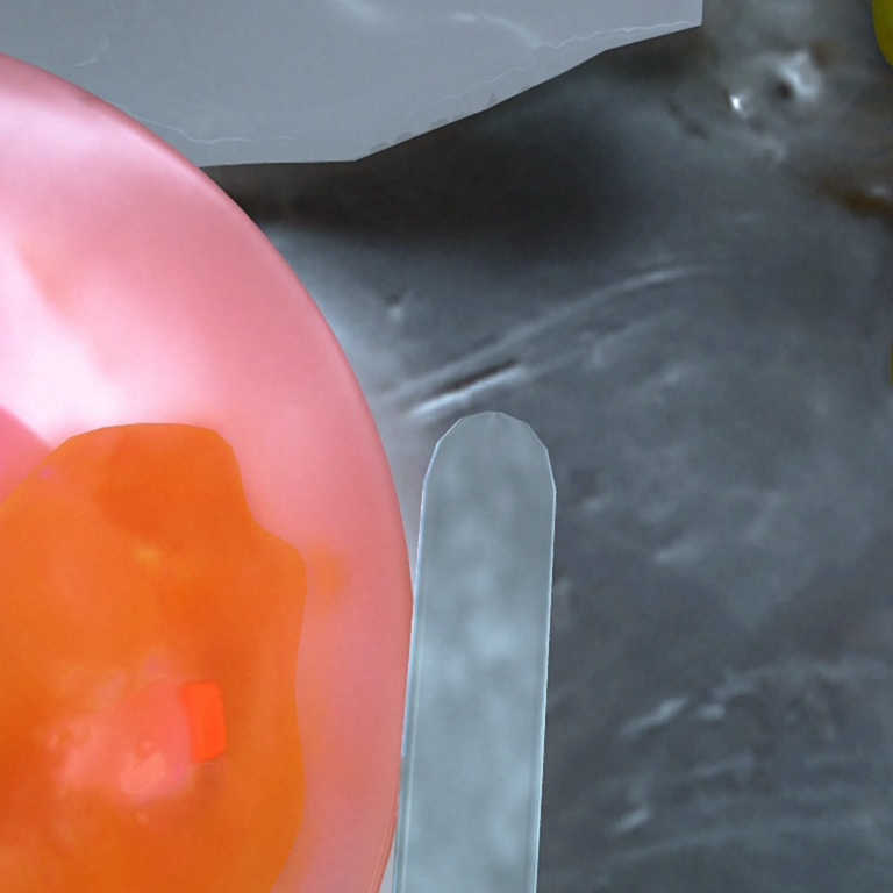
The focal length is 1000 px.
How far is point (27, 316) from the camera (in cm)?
19.0
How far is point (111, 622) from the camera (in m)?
0.185
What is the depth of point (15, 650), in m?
0.185
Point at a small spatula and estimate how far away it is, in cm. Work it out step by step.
Location: (480, 502)
Edges: (409, 650), (547, 657)
Size in the image = √((547 − 409)² + (657 − 650)²) = 138 px
Physical size ≈ 1.5 cm
Distance from the camera = focal length × physical size ÷ size in the image = 1000 × 1.5 ÷ 138 = 10.9 cm
